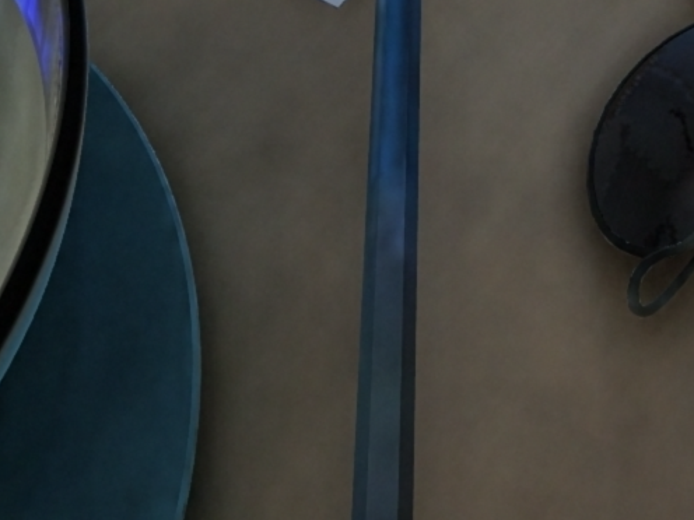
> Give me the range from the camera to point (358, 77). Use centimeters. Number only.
22.1
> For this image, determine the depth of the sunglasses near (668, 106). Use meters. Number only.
0.188
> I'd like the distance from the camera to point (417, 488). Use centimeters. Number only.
17.7
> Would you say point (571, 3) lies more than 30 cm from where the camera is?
no
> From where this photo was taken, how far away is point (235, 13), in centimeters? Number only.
23.4
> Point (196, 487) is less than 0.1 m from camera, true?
no
